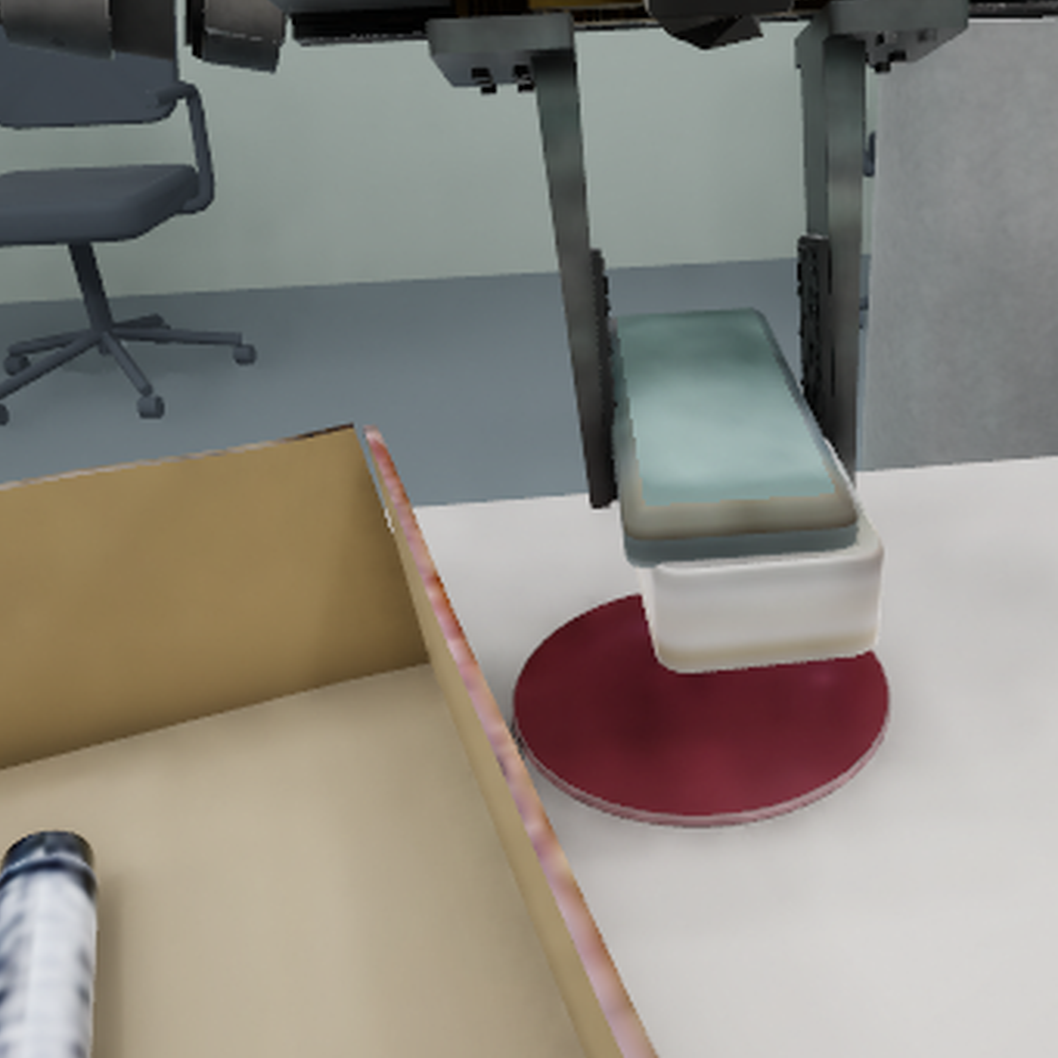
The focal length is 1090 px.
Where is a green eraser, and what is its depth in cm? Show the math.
Pixel: (761, 494)
Opposite edges: (617, 498), (846, 474)
Size in pixels = sqrt((846 - 617)^2 + (498 - 474)^2) = 230 px
Physical size ≈ 4.2 cm
Depth = focal length * physical size / size in pixels = 1090 * 4.2 / 230 = 19.9 cm
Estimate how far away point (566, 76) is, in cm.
21.0
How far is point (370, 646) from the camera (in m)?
0.269
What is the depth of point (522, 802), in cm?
13.7
